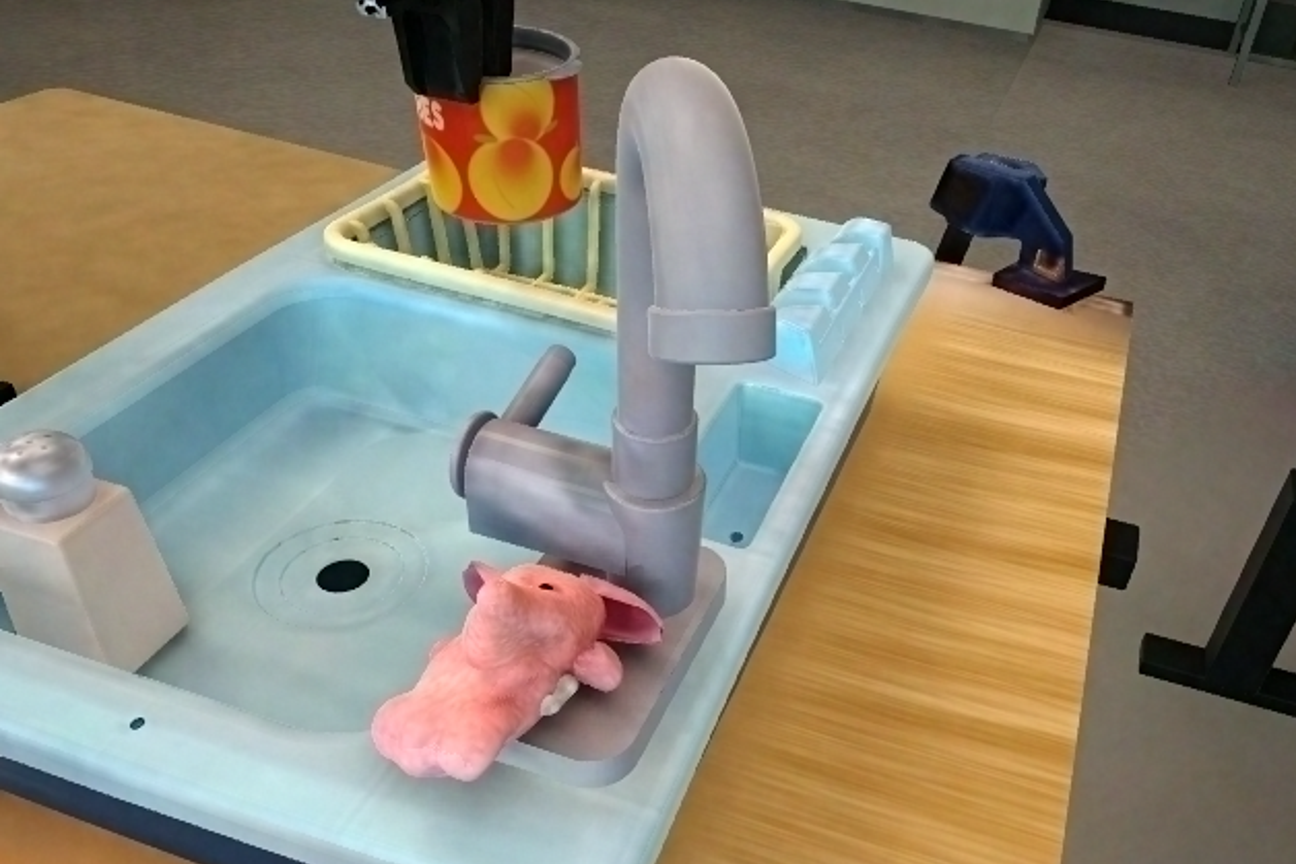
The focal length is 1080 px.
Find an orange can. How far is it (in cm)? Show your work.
Location: (521, 151)
Edges: (427, 162), (581, 146)
Size in the image = sqrt((581 - 427)**2 + (162 - 146)**2) = 155 px
Real size ~ 6.1 cm
Depth = focal length * real size / size in the image = 1080 * 6.1 / 155 = 42.5 cm
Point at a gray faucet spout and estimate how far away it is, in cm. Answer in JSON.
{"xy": [665, 145], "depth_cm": 17.4}
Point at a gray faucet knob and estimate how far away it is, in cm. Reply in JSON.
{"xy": [545, 384], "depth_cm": 30.3}
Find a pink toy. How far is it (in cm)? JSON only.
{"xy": [537, 648], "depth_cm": 25.3}
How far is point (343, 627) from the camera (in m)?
0.372
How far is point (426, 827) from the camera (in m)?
0.250
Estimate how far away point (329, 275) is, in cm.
45.0
